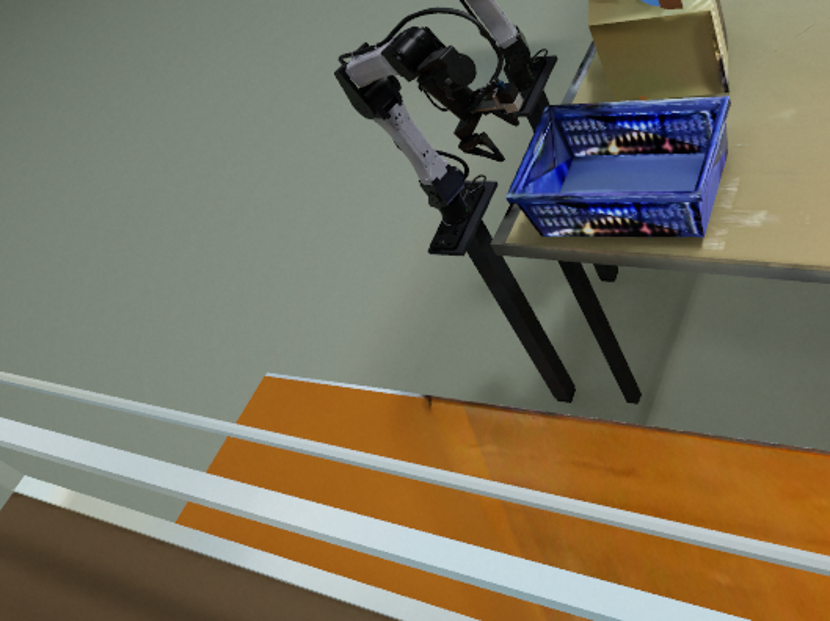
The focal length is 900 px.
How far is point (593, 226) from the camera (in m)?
1.929
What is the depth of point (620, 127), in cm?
202.5
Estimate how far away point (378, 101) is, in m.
1.848
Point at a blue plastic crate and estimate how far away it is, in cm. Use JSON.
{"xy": [662, 173], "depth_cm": 200.6}
